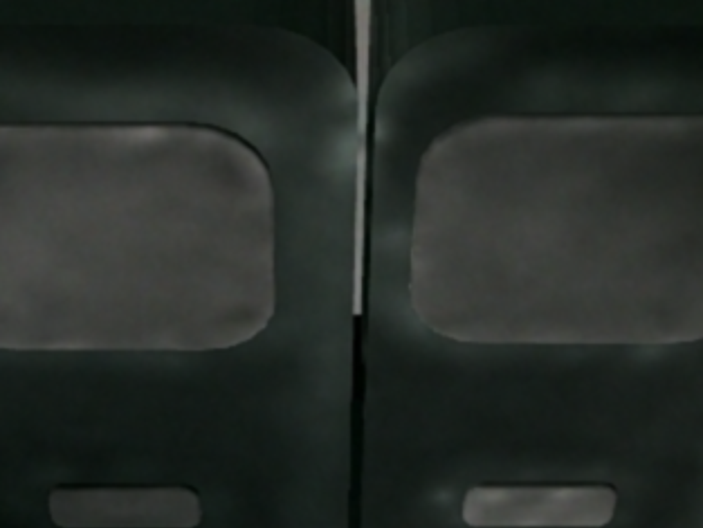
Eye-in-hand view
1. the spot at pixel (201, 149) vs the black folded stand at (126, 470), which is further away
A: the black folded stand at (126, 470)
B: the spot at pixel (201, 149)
A
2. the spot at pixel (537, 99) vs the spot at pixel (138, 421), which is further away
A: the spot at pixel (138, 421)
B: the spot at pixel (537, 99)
A
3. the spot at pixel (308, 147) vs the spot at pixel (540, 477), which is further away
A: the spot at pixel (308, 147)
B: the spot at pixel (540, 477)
B
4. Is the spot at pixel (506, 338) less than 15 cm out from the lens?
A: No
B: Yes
B
